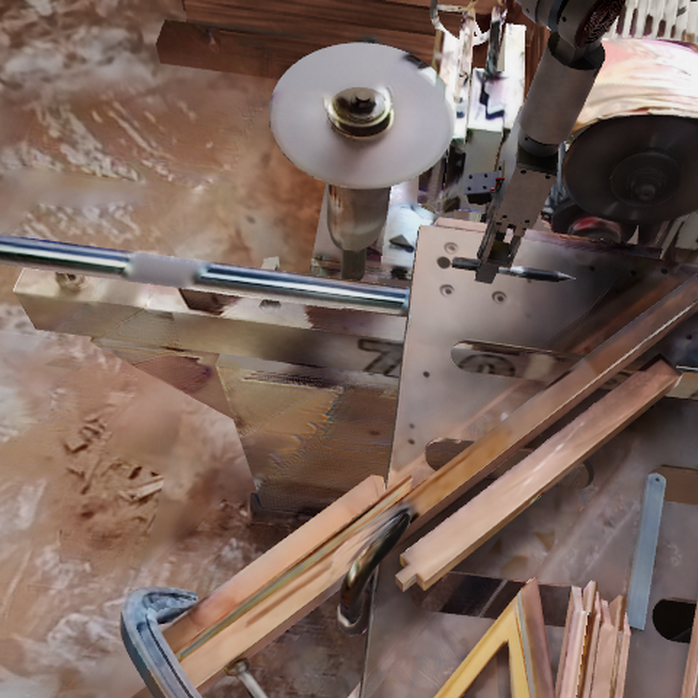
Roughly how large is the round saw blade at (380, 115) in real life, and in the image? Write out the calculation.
Physical size ≈ 24.8 cm
Edge pixels: (269, 115), (456, 115)
Size in pixels = 456 − 269 = 187 px
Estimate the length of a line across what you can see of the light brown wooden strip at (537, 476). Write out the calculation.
Physical size ≈ 4.4 cm
Edge pixels: (523, 458), (548, 489)
Size in pixels = √((548 − 523)² + (489 − 458)²) = 40 px
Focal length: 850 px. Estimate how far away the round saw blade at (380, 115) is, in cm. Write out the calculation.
Depth = focal length × physical size / size in pixels = 850 × 24.8 / 187 = 112.7 cm
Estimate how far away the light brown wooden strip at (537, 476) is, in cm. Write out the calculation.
Depth = focal length × physical size / size in pixels = 850 × 4.4 / 40 = 93.5 cm
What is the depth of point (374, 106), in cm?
112.0
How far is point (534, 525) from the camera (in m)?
0.899
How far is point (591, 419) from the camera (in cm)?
93.4
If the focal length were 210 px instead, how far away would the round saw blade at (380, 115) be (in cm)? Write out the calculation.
Depth = focal length × physical size / size in pixels = 210 × 24.8 / 187 = 27.9 cm
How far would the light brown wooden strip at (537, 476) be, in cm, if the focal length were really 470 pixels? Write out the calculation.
Depth = focal length × physical size / size in pixels = 470 × 4.4 / 40 = 51.7 cm
